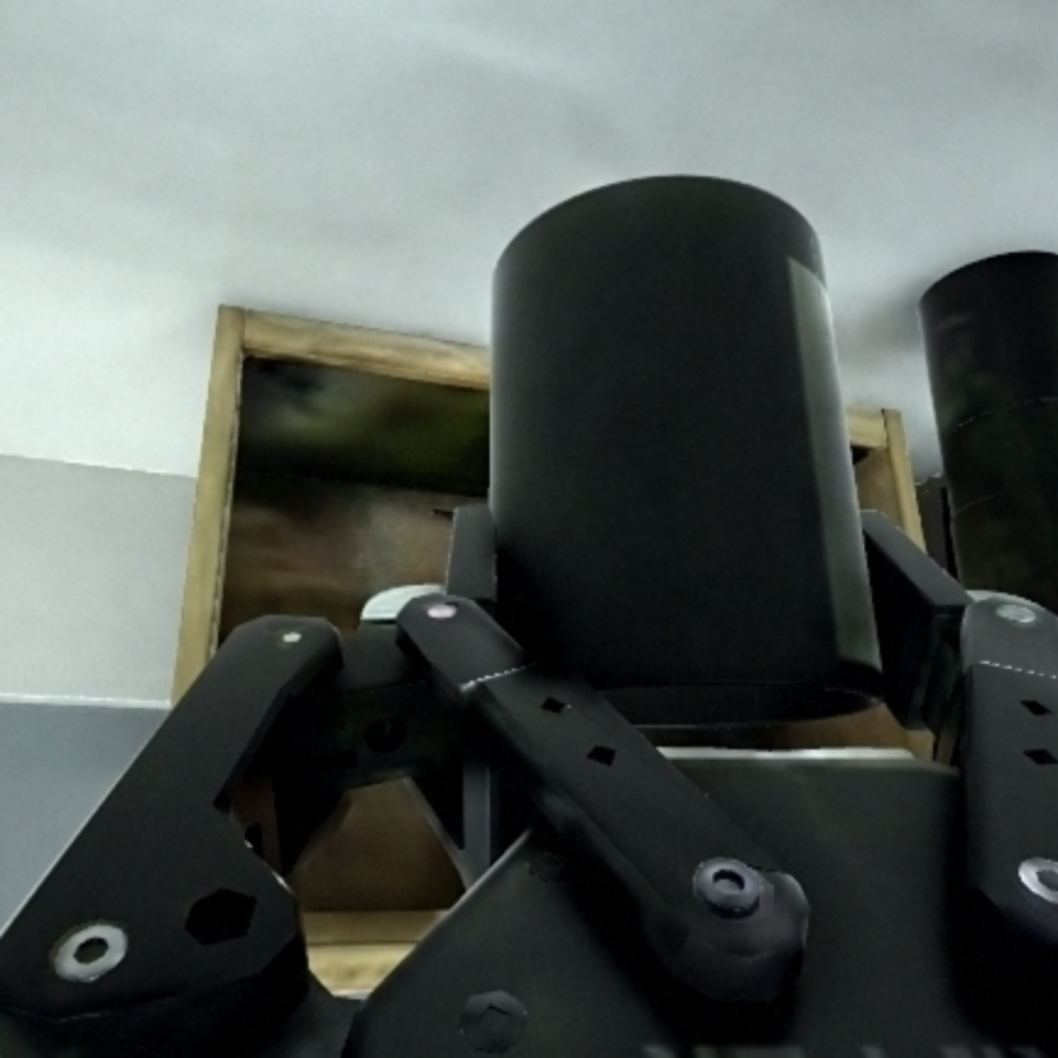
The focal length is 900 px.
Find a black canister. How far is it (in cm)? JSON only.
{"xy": [618, 532], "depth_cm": 12.9}
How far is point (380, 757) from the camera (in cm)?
11.7
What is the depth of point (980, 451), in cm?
24.6
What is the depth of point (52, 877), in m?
0.08
